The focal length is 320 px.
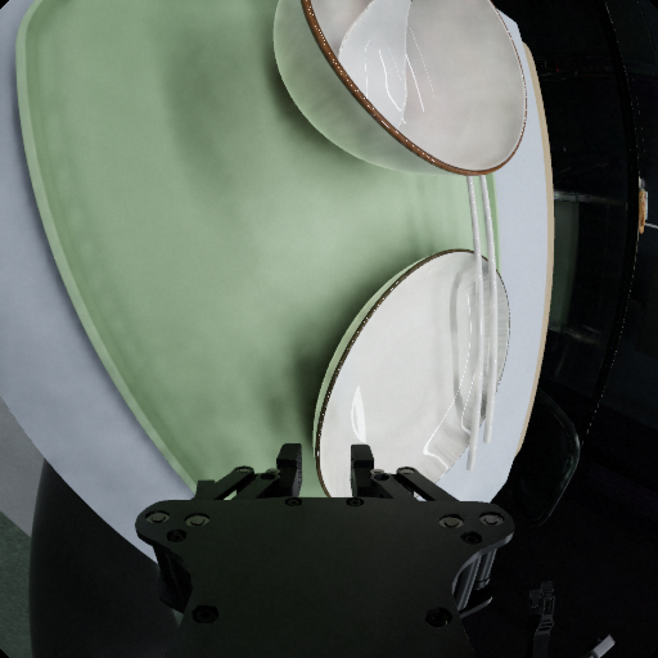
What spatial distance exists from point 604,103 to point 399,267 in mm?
1836

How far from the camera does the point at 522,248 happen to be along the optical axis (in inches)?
11.03

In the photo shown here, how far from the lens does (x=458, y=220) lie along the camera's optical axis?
0.199 meters

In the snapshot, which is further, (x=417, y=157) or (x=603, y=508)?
(x=603, y=508)

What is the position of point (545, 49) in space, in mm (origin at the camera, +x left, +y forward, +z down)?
(-865, 686, -1116)

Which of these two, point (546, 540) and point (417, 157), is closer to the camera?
point (417, 157)

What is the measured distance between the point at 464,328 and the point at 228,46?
0.228 m

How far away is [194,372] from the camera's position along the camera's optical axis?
12.6 centimetres

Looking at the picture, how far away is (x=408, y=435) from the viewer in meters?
0.218

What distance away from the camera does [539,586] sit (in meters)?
0.819

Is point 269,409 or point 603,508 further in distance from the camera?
point 603,508

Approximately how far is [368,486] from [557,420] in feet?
2.282

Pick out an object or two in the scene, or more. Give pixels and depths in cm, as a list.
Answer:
- white chopstick (480, 282): 16.6 cm

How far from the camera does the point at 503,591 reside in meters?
0.828

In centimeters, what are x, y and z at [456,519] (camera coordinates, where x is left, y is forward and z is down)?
(-3.1, 6.2, 4.6)

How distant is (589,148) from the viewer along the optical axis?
946mm

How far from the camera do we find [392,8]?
0.082 metres

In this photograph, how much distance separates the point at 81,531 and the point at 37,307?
28.9cm
